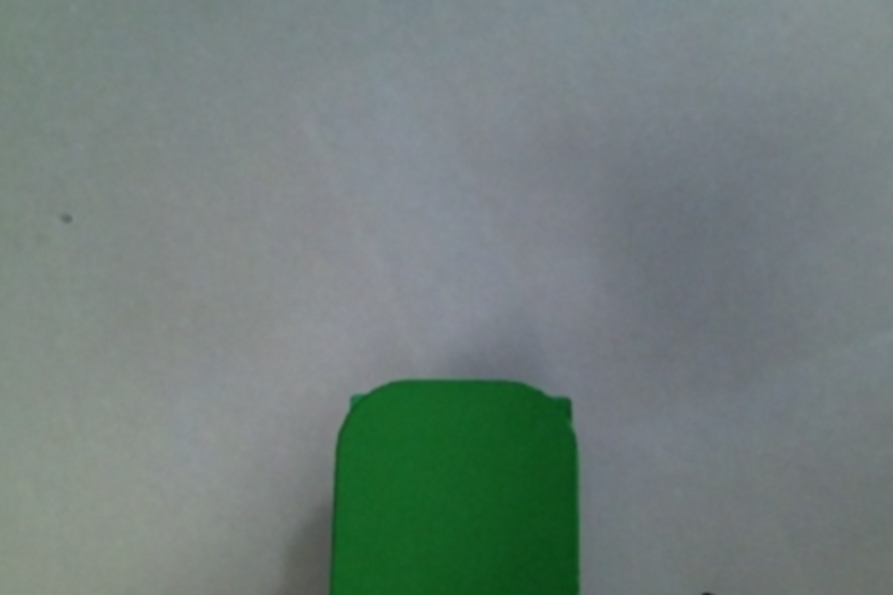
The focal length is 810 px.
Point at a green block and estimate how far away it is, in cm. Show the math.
Position in the image: (423, 541)
Endpoints: (329, 582), (578, 582)
Size in the image = 578 − 329 = 249 px
Actual size ≈ 2.8 cm
Distance = focal length × actual size / size in the image = 810 × 2.8 / 249 = 9.1 cm
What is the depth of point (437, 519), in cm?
9.1
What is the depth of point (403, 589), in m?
0.090
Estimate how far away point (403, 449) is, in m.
0.093
